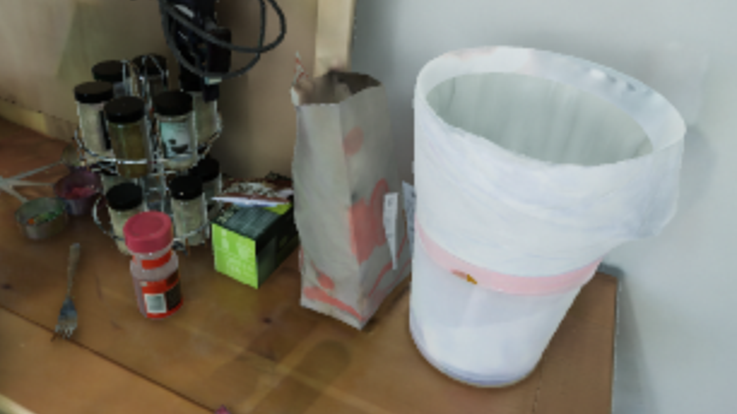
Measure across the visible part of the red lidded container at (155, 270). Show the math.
True span: about 5.0 cm
Opposite edges: (135, 286), (180, 277)
Span in pixels = sqrt((180 - 135)^2 + (286 - 277)^2) = 46 px
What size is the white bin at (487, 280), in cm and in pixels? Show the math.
True span: about 31.9 cm
Opposite edges: (544, 348), (551, 53)
Span in pixels = sqrt((551 - 544)^2 + (348 - 53)^2) = 295 px
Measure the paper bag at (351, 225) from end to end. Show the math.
True span: about 31.3 cm
Opposite edges: (339, 72), (360, 329)
Span in pixels = sqrt((360 - 339)^2 + (329 - 72)^2) = 258 px
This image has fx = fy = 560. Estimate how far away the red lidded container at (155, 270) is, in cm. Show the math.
Distance from the camera = focal length * true span / span in pixels = 560 * 5.0 / 46 = 60.9 cm
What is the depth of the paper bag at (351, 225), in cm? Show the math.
Distance from the camera = focal length * true span / span in pixels = 560 * 31.3 / 258 = 67.9 cm
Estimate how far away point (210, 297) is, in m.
0.71
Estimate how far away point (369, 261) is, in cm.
64.8
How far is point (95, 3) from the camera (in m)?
0.81
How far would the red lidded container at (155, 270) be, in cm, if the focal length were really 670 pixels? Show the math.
Distance from the camera = focal length * true span / span in pixels = 670 * 5.0 / 46 = 72.8 cm
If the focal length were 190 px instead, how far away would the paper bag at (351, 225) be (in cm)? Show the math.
Distance from the camera = focal length * true span / span in pixels = 190 * 31.3 / 258 = 23.1 cm
